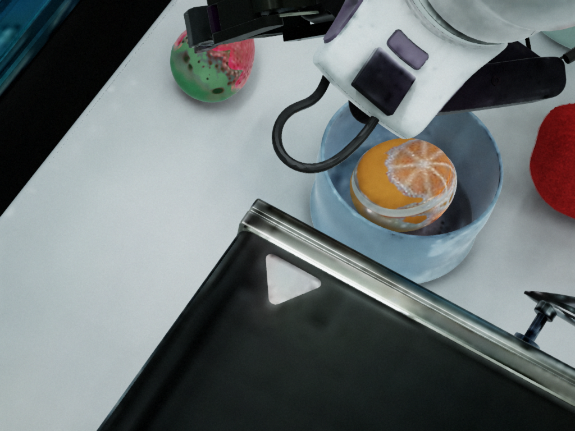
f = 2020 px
The z-distance from the camera to point (x=189, y=372) is 3 feet.
Point (x=18, y=129) lies at a distance from point (x=419, y=204) of about 1 foot.
Measured from the camera, point (x=18, y=129) is 5 feet away.
Relative to the camera, point (x=329, y=202) sits at a depth of 4 feet.
